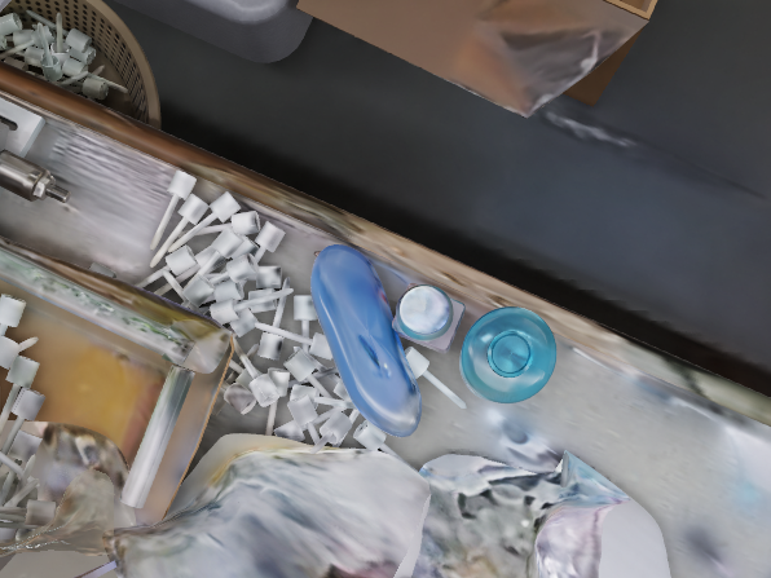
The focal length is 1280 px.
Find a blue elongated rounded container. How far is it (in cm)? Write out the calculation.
Location: (392, 400)
Edges: (330, 245), (397, 437)
Apparent size = sqrt((397 - 330)^2 + (437 - 245)^2) = 203 px
Real size: about 17.7 cm
Depth = focal length * real size / apparent size = 1280 * 17.7 / 203 = 111.6 cm
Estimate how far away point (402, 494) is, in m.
1.087
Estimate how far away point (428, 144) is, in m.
1.857
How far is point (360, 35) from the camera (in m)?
1.443
